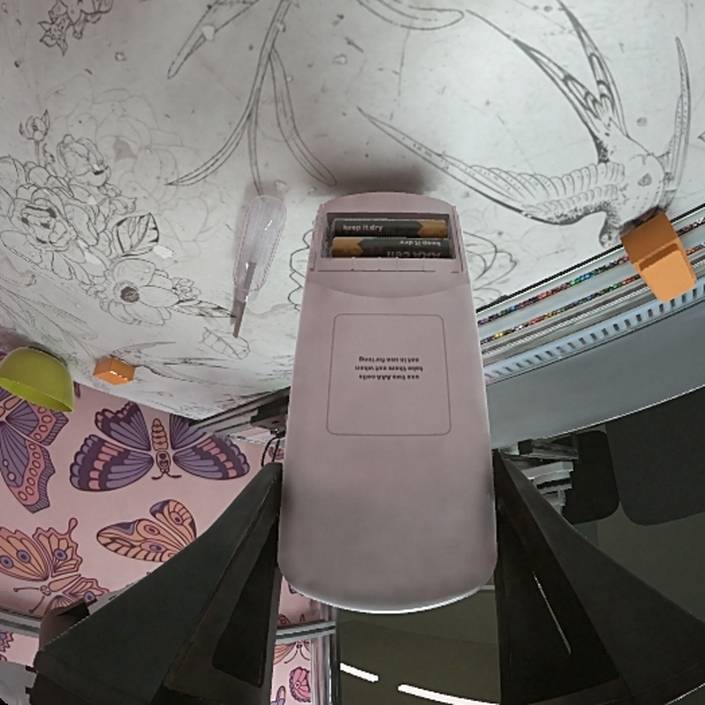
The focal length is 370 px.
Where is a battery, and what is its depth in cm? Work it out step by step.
Location: (372, 226)
Edges: (332, 230), (448, 230)
Size in the image = 448 - 332 = 116 px
True size ~ 4.3 cm
Depth = focal length * true size / size in the image = 370 * 4.3 / 116 = 13.7 cm
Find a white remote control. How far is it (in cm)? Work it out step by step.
Location: (415, 374)
Edges: (289, 402), (486, 402)
Size in the image = 486 - 289 = 197 px
True size ~ 5.4 cm
Depth = focal length * true size / size in the image = 370 * 5.4 / 197 = 10.1 cm
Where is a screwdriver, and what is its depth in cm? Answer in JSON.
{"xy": [249, 272], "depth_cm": 17.7}
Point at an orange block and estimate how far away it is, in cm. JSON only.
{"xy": [672, 275], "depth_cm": 17.1}
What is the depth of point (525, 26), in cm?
9.3
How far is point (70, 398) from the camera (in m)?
0.315
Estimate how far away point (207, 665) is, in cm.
3.5
